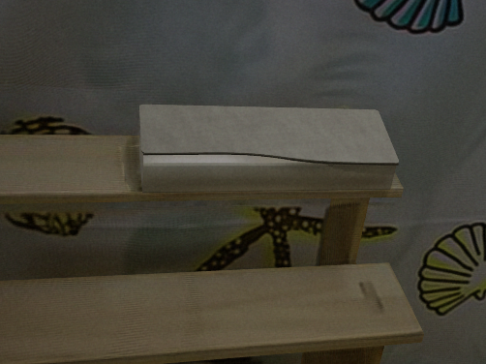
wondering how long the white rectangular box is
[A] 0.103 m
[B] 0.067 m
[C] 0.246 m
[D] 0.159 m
D

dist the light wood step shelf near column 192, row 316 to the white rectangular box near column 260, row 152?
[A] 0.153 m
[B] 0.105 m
B

